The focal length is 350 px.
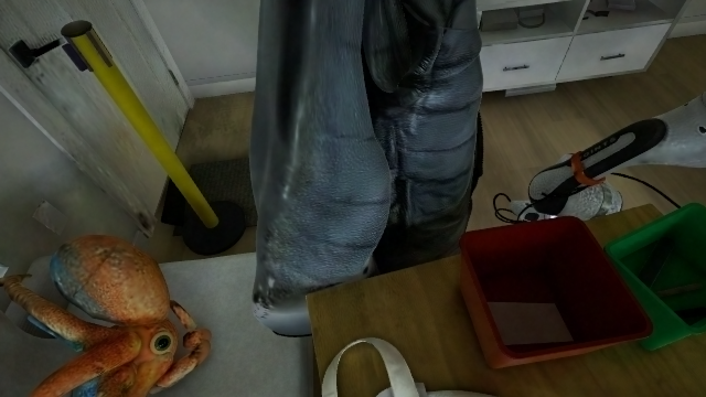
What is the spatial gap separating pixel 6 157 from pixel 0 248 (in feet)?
0.894

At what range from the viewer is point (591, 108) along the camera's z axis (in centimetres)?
201.0

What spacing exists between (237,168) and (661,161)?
1779 millimetres

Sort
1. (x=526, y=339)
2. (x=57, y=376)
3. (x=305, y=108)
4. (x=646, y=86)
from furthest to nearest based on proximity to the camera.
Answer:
(x=646, y=86) → (x=57, y=376) → (x=526, y=339) → (x=305, y=108)

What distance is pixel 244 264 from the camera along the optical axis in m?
1.077

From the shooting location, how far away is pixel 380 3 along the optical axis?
272mm

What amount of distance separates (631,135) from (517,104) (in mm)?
1650

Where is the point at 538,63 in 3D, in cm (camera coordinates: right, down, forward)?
(99.9, -72.6, 187.5)

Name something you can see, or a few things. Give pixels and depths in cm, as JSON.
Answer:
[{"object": "cabinet drawer", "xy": [509, 61], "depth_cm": 184.9}, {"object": "red tub", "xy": [523, 271], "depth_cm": 44.0}]

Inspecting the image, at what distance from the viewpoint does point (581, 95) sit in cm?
208.9

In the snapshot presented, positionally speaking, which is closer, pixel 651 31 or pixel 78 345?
pixel 78 345

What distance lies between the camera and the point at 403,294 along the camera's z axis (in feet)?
1.431

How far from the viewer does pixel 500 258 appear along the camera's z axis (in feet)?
1.361

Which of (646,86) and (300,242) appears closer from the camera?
(300,242)

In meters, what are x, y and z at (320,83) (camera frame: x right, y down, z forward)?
(-0.028, -0.098, 0.297)

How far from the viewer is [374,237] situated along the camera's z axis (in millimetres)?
409

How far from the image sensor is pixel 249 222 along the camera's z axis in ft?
5.560

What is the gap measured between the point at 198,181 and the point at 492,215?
152.2cm
